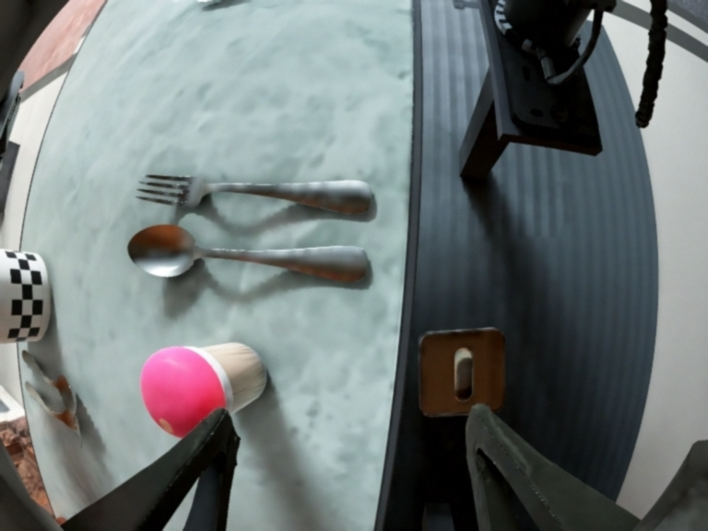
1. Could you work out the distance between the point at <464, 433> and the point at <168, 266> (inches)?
about 19.8 in
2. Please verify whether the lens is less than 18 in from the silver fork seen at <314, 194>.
yes
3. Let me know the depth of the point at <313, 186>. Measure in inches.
about 8.2 in
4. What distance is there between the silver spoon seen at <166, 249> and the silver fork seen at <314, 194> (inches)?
about 5.0 in
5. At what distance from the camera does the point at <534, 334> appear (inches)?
about 18.5 in
